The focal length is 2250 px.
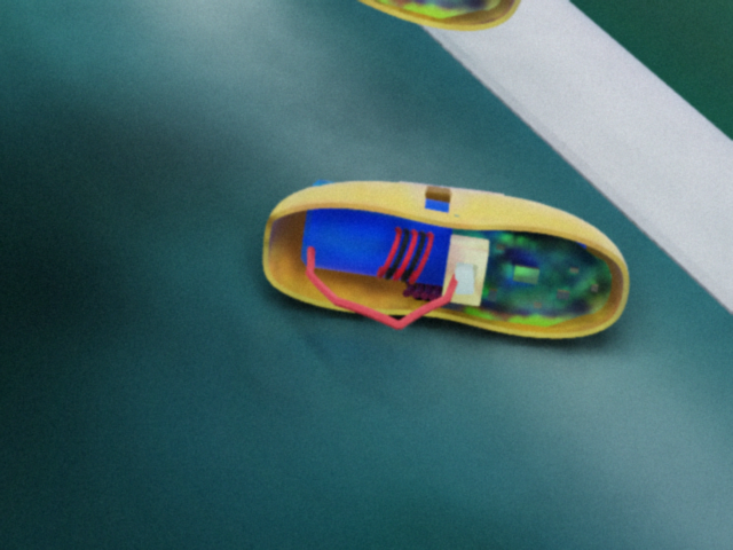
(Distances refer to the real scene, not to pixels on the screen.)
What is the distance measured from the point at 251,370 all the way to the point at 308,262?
3.0cm

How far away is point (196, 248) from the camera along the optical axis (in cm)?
57.2

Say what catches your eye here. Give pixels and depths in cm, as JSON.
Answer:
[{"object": "lead plug", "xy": [466, 275], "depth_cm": 54.2}]

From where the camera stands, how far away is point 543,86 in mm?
643

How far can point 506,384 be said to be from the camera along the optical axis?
21.56 inches

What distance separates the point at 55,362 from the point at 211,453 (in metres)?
0.05

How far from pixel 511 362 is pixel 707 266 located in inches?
2.69

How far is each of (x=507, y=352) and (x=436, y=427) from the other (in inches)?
1.37

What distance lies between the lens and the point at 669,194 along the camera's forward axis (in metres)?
0.61

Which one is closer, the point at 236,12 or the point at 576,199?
the point at 576,199

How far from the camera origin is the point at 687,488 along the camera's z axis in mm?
528

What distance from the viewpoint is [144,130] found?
0.61 metres

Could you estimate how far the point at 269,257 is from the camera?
0.56 m

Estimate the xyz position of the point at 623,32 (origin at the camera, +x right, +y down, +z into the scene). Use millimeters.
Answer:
(79, -75, 693)

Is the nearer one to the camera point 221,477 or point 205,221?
point 221,477

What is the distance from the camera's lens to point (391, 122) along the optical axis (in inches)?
24.59

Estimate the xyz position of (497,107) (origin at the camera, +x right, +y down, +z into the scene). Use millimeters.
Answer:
(37, -47, 637)

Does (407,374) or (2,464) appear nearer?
(2,464)
